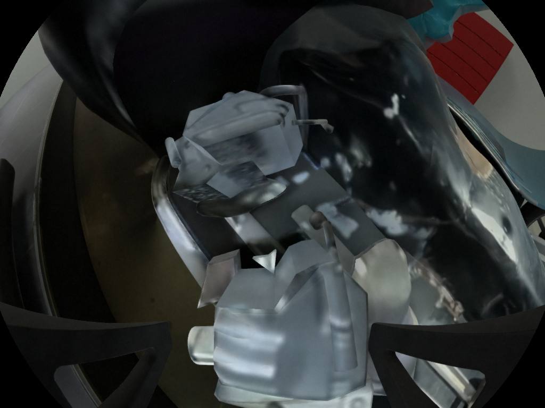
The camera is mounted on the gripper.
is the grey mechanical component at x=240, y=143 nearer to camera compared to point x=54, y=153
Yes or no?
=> Yes.
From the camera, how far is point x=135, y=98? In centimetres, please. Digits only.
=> 9.7
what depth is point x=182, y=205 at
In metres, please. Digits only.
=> 0.167
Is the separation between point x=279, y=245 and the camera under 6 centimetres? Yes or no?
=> No.
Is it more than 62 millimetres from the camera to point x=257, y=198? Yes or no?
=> Yes.
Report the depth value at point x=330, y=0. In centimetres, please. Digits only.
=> 10.4
